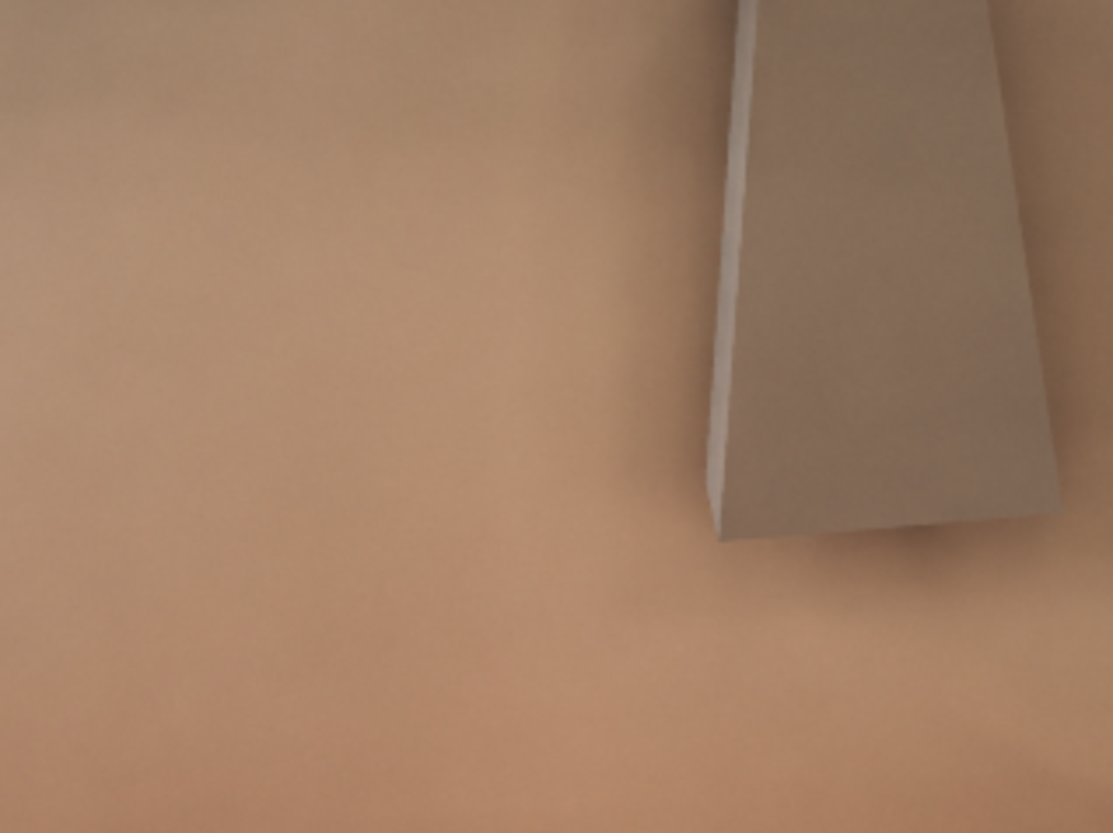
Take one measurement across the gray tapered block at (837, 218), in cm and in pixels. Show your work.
Real size ≈ 7.0 cm
Endpoints: (724, 228), (1017, 204)
Size in the image = sqrt((1017 - 724)^2 + (228 - 204)^2) = 294 px
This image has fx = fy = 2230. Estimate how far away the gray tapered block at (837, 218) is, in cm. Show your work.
Depth = focal length * real size / size in the image = 2230 * 7.0 / 294 = 53.1 cm
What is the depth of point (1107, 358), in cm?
58.8
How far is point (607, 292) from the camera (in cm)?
58.4
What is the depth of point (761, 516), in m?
0.566
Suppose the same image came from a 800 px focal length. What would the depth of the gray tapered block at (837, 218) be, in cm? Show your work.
Depth = focal length * real size / size in the image = 800 * 7.0 / 294 = 19.0 cm
